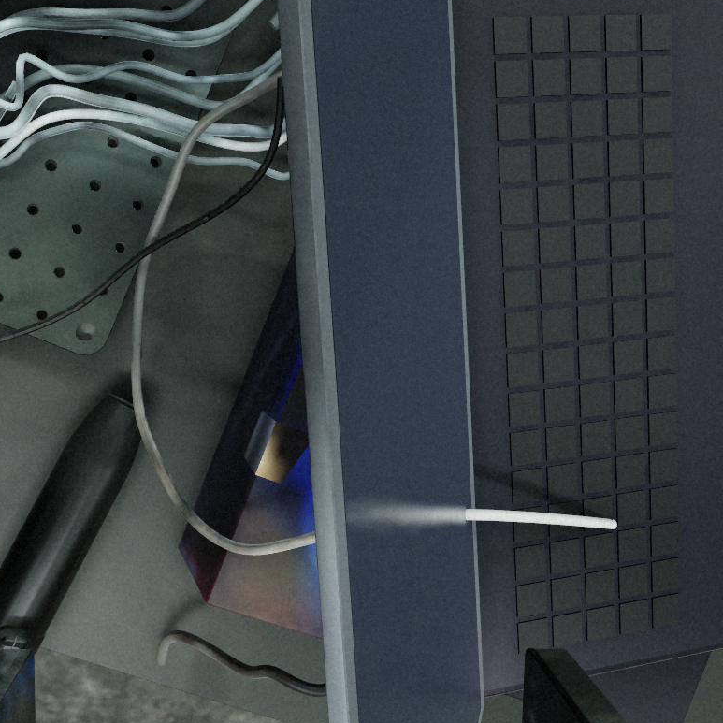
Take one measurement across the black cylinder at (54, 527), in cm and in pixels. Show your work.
Real size ~ 3.8 cm
Endpoints: (28, 514), (90, 546)
Apparent size = sqrt((90 - 28)**2 + (546 - 514)**2) = 70 px
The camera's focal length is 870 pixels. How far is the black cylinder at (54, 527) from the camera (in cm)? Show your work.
Distance = focal length * real size / apparent size = 870 * 3.8 / 70 = 47.2 cm
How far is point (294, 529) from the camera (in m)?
0.437
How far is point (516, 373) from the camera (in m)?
0.409
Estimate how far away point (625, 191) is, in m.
0.412
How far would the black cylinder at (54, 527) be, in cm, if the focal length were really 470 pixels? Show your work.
Distance = focal length * real size / apparent size = 470 * 3.8 / 70 = 25.5 cm
